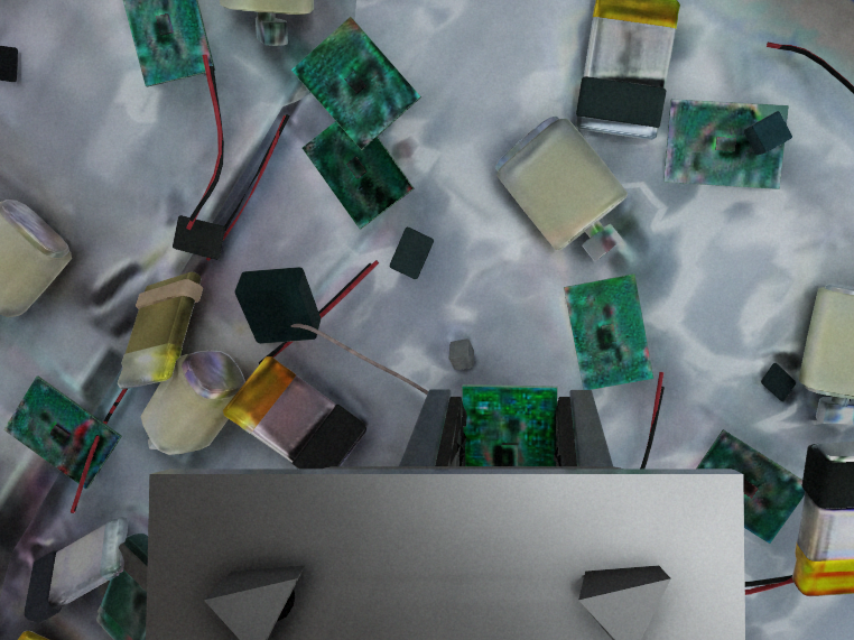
Determine the vertical component, in the gripper camera image, of the battery seen at 158,299's offset from the gripper's pointing line.
Offset is 12 millimeters up.
Compute the left/right, up/down and forward/back components of the move to the board seen at 697,139, in the hand frame.
That's 43 millimeters to the right, 49 millimeters up and 59 millimeters forward.
Would the battery seen at 158,299 remain out ahead of the end effector after it moves 70 millimeters forward?
no
